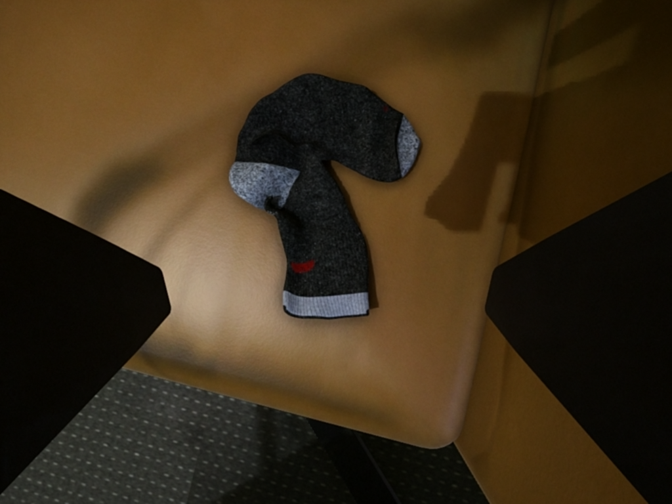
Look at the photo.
* **viewer distance to the sock seen at x=291, y=134:** 0.25 m
* **line length the sock seen at x=291, y=134 to point x=593, y=69:** 0.21 m
* **closer one (point x=388, y=282, point x=254, y=499):** point x=388, y=282
* **distance between point x=358, y=116 and point x=388, y=282:** 0.14 m
* **point x=190, y=92 range from camera:** 0.27 m
